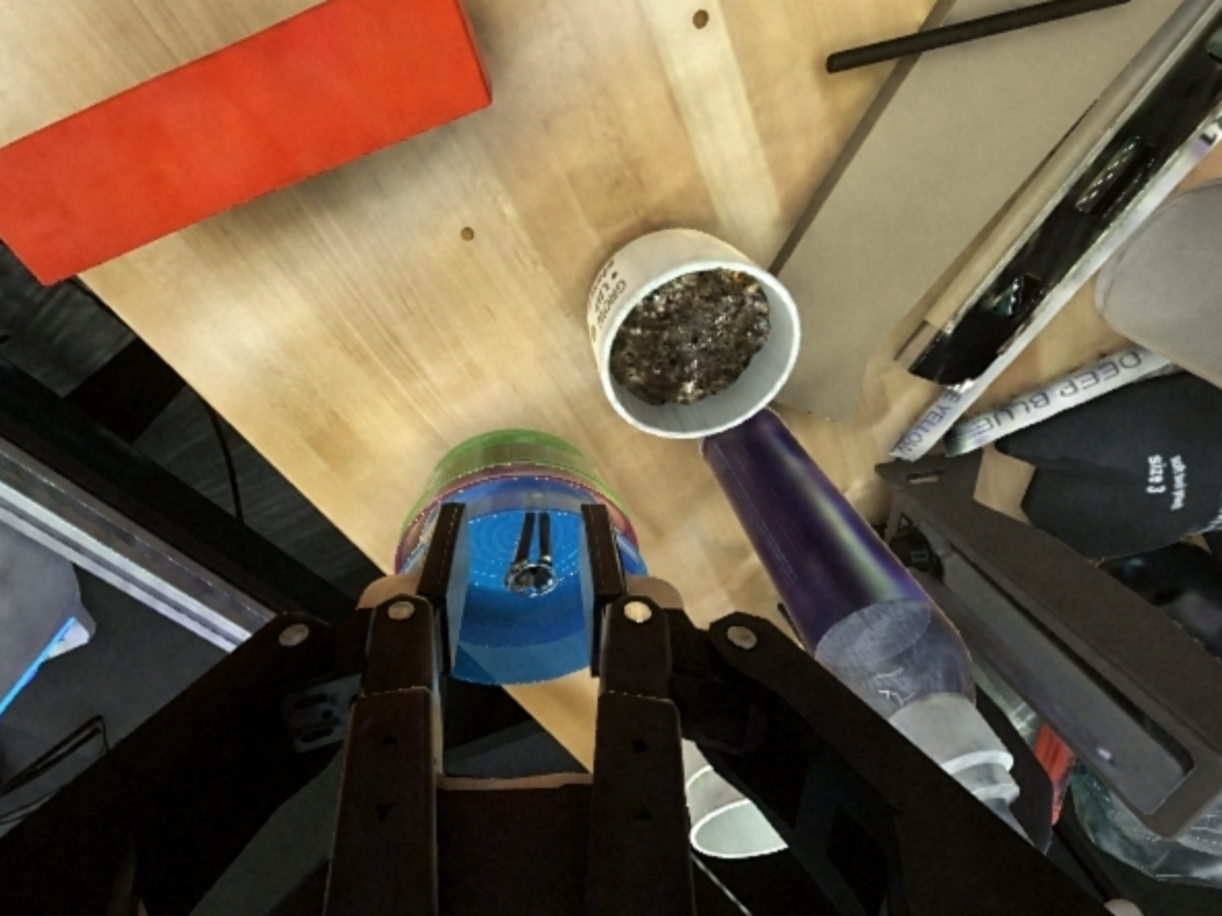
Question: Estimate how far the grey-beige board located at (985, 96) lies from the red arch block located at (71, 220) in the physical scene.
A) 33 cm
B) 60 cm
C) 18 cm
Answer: A) 33 cm

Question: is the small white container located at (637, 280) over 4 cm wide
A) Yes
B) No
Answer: A) Yes

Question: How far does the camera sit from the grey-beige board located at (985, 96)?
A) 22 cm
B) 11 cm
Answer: A) 22 cm

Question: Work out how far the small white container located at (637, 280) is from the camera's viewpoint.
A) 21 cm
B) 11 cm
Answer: A) 21 cm

